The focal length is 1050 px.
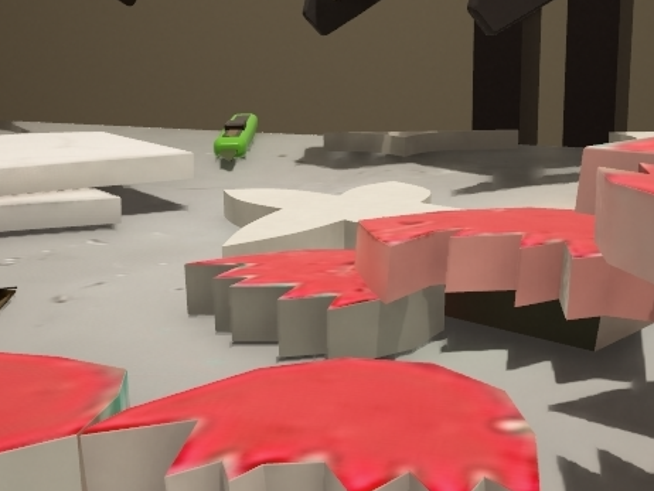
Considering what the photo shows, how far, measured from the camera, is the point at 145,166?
35.3cm

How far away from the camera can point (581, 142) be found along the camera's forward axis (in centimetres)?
106.0

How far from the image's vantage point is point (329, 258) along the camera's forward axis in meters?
0.24

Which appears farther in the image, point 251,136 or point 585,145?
point 585,145

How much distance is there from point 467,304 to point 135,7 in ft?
6.77

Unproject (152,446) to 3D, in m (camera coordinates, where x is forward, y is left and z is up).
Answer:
(0.140, 0.024, -0.027)

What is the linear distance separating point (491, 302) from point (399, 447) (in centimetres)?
9.5

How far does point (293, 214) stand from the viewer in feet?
1.00

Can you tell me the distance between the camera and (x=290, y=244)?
0.28m

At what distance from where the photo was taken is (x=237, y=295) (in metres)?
0.21

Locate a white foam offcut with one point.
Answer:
[419,139]

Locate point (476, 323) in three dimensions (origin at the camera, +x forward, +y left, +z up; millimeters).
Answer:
(227, -32, -17)

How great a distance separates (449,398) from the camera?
151mm

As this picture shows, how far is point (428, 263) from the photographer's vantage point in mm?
208

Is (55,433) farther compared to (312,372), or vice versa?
(312,372)

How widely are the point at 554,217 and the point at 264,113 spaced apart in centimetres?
193.4

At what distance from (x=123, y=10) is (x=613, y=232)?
2164 millimetres

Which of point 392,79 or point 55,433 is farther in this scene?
point 392,79
